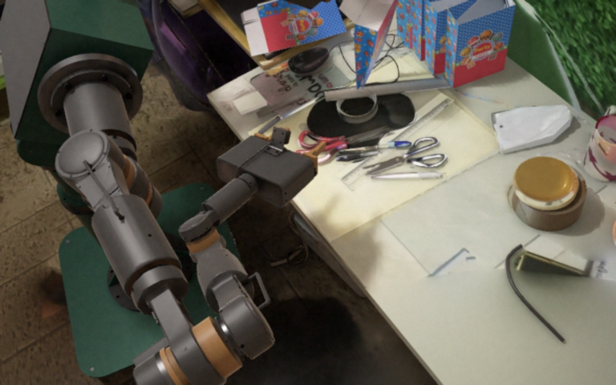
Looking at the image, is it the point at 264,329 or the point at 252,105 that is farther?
the point at 252,105

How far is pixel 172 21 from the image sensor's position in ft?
7.559

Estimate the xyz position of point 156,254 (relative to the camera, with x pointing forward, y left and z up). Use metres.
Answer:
(0.759, 0.177, -0.073)

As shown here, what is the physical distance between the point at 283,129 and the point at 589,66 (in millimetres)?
622

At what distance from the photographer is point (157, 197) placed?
3.278ft

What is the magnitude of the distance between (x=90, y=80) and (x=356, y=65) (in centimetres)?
51.9

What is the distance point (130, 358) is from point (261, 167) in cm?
90.0

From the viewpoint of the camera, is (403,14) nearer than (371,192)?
No

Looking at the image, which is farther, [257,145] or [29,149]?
[29,149]

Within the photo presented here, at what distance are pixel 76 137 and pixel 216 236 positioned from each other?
0.812 feet

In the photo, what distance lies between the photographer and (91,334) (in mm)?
1770

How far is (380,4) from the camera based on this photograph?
4.004 feet

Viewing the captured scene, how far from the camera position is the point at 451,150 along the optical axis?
1.335 meters

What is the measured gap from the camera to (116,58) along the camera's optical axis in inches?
41.27

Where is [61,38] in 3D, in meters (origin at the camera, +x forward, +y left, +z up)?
(1.014, 0.386, 0.242)

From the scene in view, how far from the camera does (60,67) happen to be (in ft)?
3.308

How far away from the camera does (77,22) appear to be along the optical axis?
1.040 m
